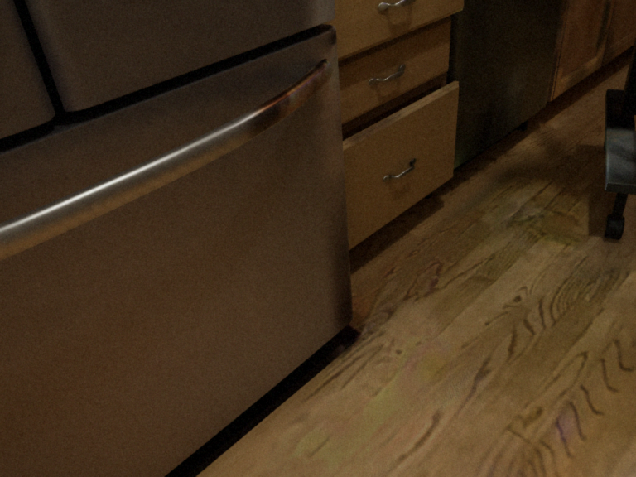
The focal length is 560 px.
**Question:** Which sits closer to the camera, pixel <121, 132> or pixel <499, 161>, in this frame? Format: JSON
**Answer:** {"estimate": "pixel <121, 132>"}

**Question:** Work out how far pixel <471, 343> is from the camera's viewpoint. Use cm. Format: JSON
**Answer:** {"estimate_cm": 118.9}

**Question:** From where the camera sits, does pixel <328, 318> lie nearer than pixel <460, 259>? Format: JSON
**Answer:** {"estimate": true}

